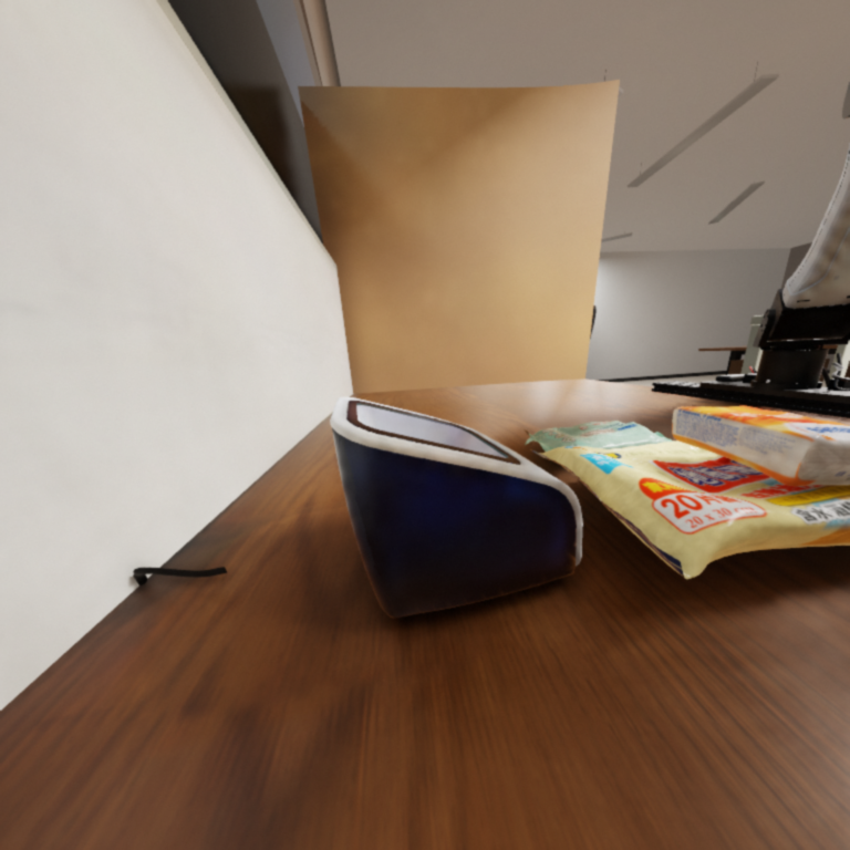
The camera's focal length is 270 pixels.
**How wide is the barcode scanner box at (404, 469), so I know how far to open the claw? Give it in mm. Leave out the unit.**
82

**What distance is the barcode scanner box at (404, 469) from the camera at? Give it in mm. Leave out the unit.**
96

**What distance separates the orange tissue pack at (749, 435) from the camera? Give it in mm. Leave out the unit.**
141

